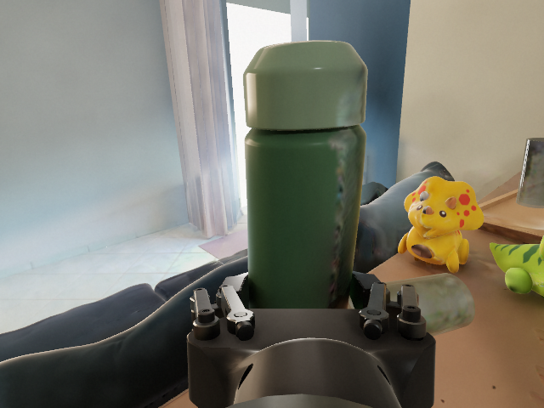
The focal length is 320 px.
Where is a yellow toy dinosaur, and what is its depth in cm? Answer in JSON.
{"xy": [442, 210], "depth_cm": 42.6}
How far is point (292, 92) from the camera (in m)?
0.14
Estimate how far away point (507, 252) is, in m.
0.42
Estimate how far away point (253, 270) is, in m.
0.19
